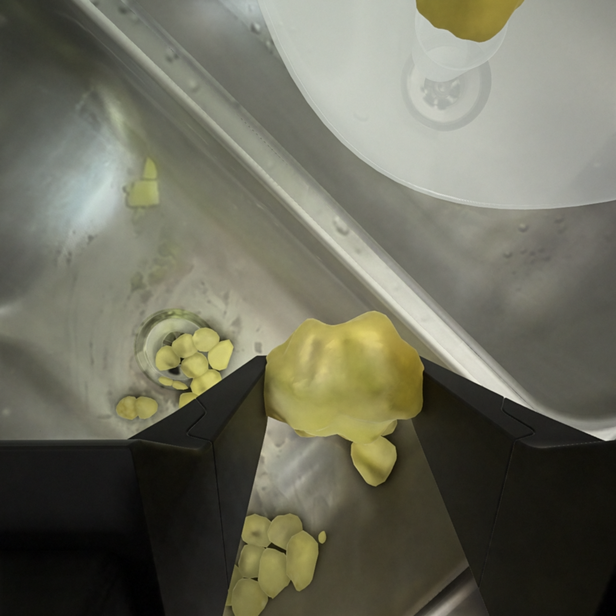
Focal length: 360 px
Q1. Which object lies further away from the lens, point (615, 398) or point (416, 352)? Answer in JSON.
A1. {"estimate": "point (615, 398)"}

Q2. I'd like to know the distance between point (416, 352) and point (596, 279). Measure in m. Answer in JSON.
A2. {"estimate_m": 0.273}

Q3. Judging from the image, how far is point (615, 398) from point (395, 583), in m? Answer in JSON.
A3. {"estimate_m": 0.174}

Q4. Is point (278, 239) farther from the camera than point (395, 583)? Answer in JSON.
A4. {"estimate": true}

